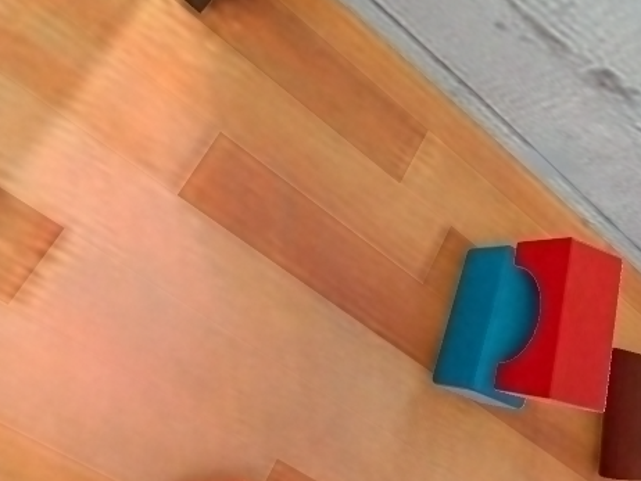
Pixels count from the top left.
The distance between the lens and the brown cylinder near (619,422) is 320 millimeters.
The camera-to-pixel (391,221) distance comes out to 291 millimeters.
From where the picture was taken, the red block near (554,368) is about 248 millimeters away.
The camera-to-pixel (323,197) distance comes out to 277 millimeters.
